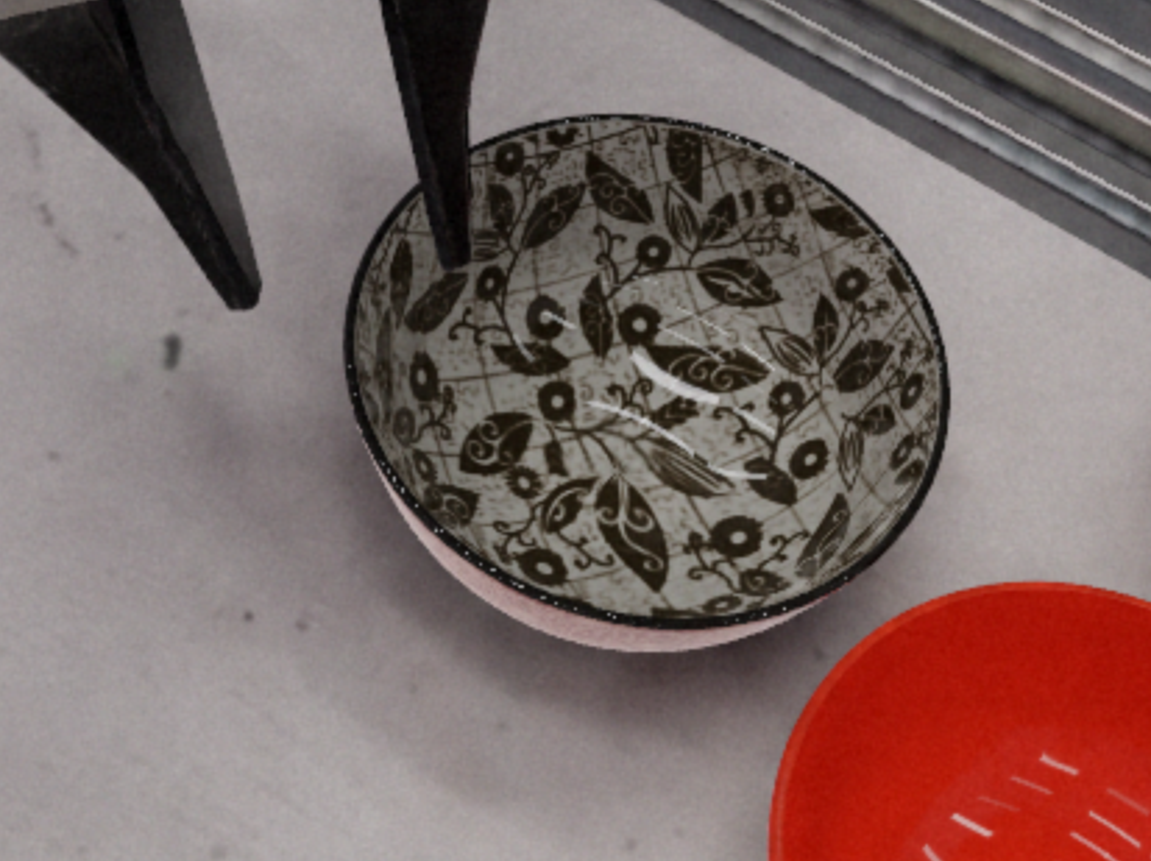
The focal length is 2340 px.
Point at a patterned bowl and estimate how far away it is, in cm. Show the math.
Position in the image: (561, 447)
Edge pixels: (489, 139), (802, 609)
Span in the image = sqrt((802 - 489)^2 + (609 - 139)^2) = 565 px
Physical span: about 11.5 cm
Depth = focal length * physical span / span in the image = 2340 * 11.5 / 565 = 47.6 cm
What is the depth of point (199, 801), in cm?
45.0
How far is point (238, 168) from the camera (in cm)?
53.2
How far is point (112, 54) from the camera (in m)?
0.348
